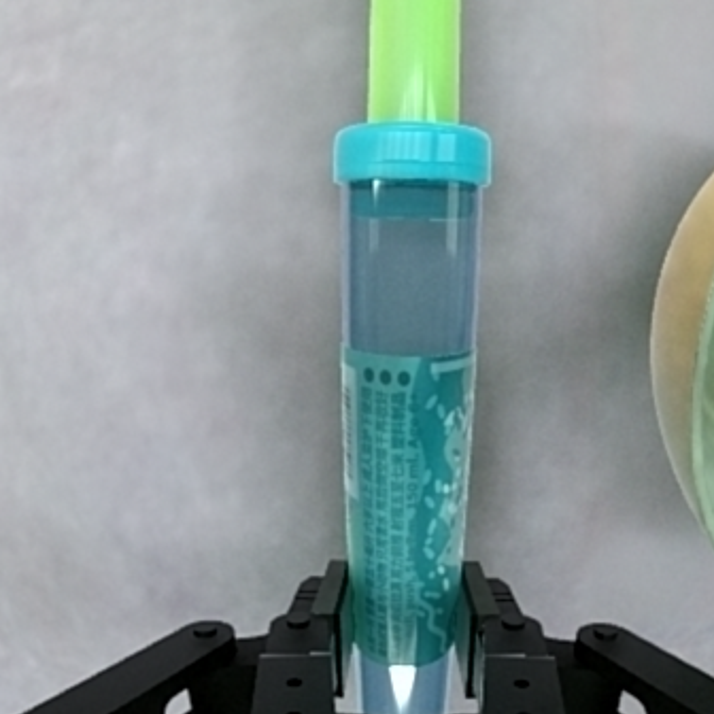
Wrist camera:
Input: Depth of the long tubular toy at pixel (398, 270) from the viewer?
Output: 102 mm
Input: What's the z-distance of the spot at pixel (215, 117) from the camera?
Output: 132 mm
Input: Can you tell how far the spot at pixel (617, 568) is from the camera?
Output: 155 mm
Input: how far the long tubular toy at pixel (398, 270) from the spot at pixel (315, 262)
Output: 43 mm
